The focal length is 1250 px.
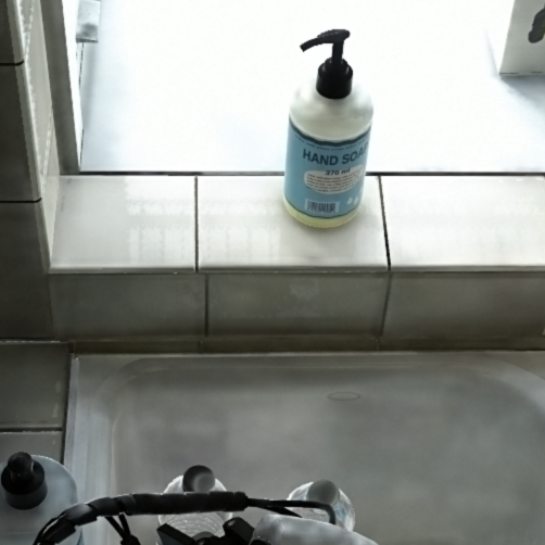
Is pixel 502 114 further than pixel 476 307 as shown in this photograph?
Yes

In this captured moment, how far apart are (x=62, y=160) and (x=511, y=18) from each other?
1.407ft

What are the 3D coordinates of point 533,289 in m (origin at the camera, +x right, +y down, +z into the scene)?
(0.222, 0.014, 1.060)

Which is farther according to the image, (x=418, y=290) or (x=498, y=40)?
(x=498, y=40)

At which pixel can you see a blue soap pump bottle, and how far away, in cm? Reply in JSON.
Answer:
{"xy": [331, 157], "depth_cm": 99.2}

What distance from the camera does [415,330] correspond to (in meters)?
1.09

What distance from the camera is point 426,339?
1099 millimetres

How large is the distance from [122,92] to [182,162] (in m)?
0.11

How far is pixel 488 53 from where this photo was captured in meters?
1.22

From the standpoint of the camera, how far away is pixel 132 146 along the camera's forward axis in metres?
1.11

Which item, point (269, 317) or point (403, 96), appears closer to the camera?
point (269, 317)

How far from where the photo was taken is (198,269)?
3.364 feet

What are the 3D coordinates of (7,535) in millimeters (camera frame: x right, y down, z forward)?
(-160, 159, 758)

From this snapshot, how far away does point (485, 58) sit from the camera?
3.995ft

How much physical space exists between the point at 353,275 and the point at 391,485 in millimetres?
250

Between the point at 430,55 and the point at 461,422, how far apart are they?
14.14 inches

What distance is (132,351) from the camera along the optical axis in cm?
107.7

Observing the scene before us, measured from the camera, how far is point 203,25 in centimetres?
123.1
